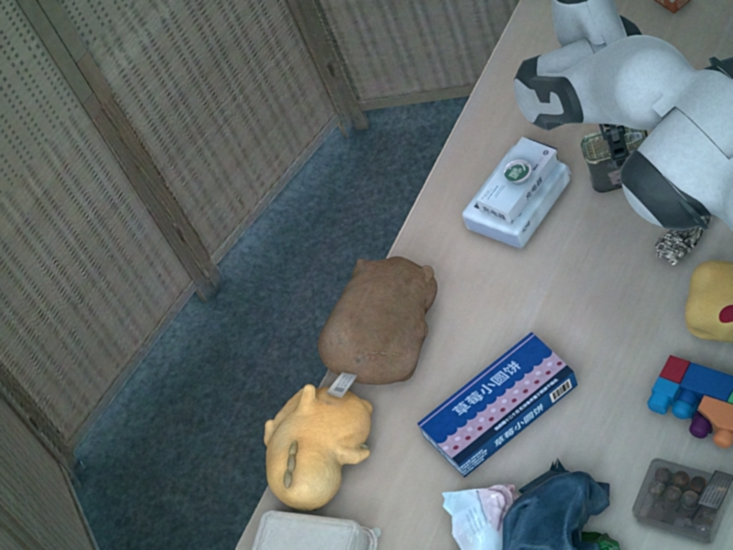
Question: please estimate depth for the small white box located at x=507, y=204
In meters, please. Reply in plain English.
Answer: 2.5 metres, roughly.

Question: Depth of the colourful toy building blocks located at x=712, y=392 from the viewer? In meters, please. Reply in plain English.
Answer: It's 2.3 metres away.

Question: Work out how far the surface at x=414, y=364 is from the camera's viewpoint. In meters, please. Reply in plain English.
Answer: Roughly 2.4 metres.

